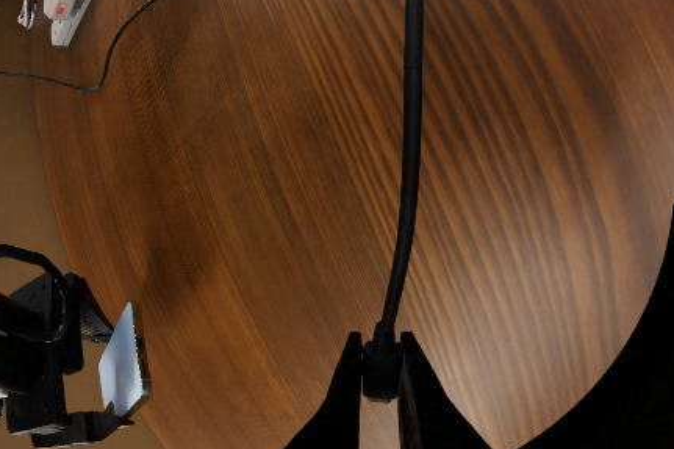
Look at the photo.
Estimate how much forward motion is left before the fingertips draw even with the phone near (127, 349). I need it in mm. 44 mm or so.
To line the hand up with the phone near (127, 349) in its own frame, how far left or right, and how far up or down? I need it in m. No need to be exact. It's 0.17 m left and 0.09 m down.
